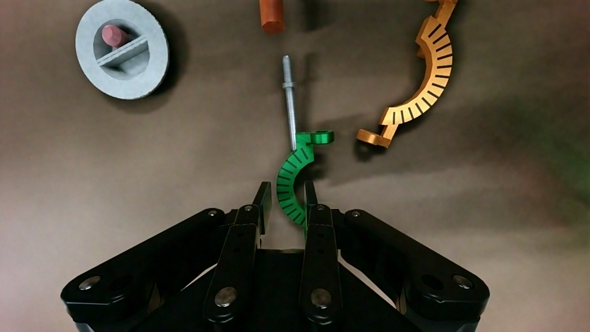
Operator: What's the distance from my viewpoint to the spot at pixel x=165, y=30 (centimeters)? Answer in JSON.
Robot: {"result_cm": 16}
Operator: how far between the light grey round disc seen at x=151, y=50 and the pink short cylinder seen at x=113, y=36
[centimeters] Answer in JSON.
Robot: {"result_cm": 3}
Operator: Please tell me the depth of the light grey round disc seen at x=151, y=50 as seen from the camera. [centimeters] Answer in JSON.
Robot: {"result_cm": 15}
